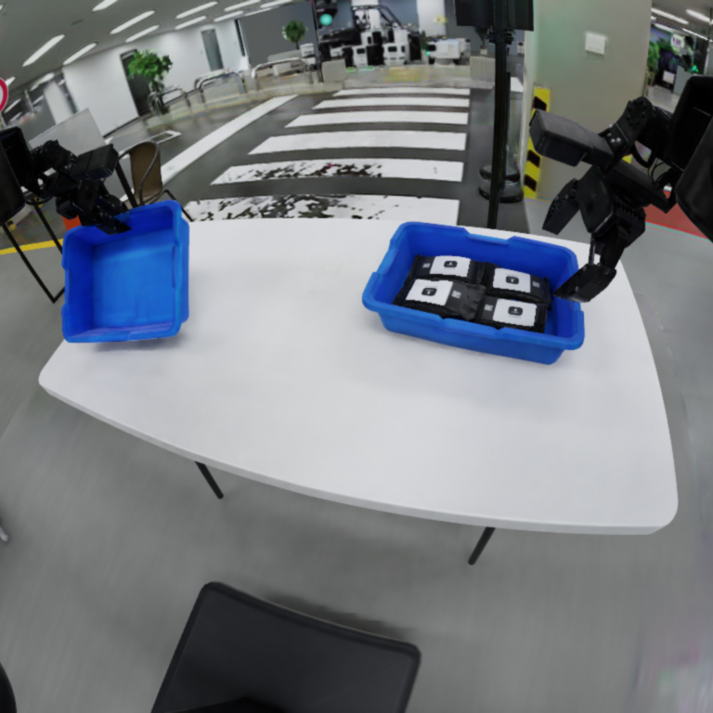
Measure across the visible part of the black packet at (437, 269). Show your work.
Physical span: about 12.9 cm
Endpoints: (410, 269), (483, 270)
Span in pixels = sqrt((483 - 410)^2 + (270 - 269)^2) = 73 px
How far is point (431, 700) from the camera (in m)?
0.724
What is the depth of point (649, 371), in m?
0.471
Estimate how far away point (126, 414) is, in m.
0.537
